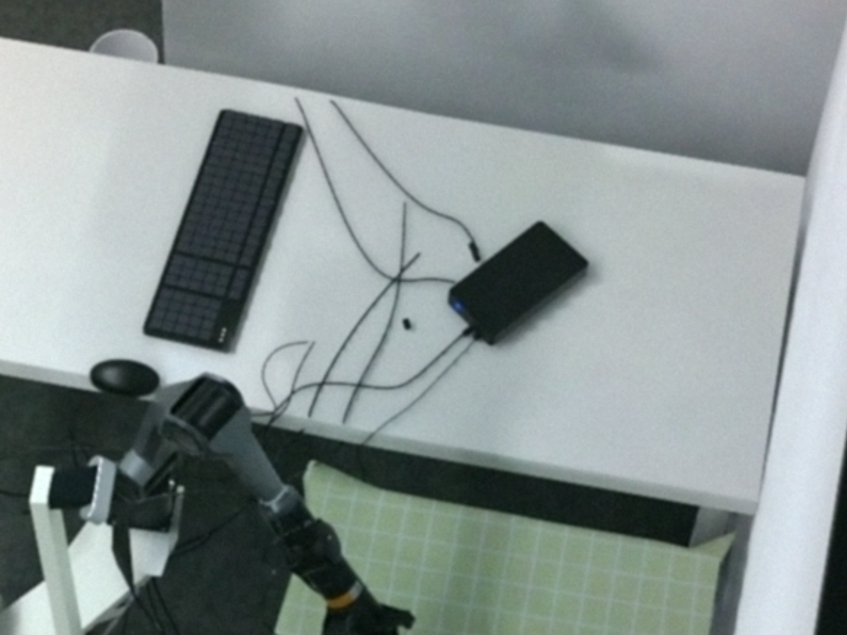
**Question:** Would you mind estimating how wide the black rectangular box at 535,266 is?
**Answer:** about 0.11 m

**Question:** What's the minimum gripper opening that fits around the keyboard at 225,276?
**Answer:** about 0.14 m

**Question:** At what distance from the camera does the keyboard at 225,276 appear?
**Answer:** about 4.38 m

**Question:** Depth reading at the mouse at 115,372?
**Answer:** about 4.27 m

